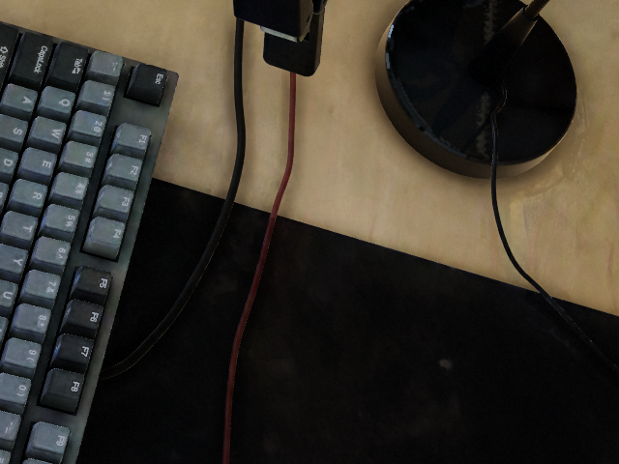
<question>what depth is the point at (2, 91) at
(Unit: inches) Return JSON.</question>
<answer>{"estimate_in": 39.8}</answer>
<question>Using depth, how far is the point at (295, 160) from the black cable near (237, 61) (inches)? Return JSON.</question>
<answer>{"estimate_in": 2.6}</answer>
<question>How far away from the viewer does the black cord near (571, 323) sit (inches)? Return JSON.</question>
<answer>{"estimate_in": 41.7}</answer>
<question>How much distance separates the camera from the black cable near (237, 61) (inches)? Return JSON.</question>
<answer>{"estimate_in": 42.3}</answer>
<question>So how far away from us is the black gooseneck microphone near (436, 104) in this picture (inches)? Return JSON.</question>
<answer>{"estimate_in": 42.8}</answer>
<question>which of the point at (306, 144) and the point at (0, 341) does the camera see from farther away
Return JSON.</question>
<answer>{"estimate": "point at (306, 144)"}</answer>
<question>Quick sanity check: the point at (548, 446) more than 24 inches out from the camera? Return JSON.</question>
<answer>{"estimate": true}</answer>
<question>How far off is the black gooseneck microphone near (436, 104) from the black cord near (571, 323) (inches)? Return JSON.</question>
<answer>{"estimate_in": 5.7}</answer>
